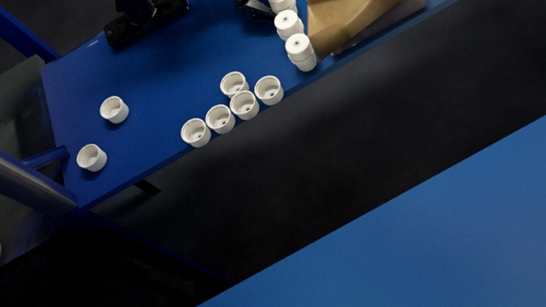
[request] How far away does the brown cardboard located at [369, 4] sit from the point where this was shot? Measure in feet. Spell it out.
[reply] Three feet.
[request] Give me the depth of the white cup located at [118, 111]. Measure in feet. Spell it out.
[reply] Four feet.
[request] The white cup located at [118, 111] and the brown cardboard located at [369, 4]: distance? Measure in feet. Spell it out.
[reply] Two feet.
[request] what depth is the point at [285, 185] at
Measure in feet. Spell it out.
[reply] Six feet.
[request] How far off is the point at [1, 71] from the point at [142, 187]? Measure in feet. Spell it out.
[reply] Four feet.
